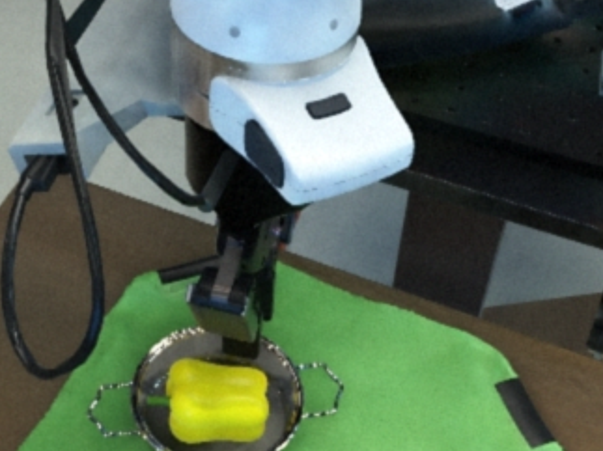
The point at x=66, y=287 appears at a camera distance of 79.3 centimeters.
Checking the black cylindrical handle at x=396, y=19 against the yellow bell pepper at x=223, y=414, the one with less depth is the yellow bell pepper.
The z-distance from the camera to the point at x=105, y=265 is 80.7 centimeters.
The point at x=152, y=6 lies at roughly 65.1 centimeters from the camera.
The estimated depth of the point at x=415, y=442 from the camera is 72.9 centimeters.
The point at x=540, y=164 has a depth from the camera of 83.1 centimeters.
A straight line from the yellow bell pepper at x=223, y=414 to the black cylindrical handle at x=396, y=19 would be 29.3 centimeters long.
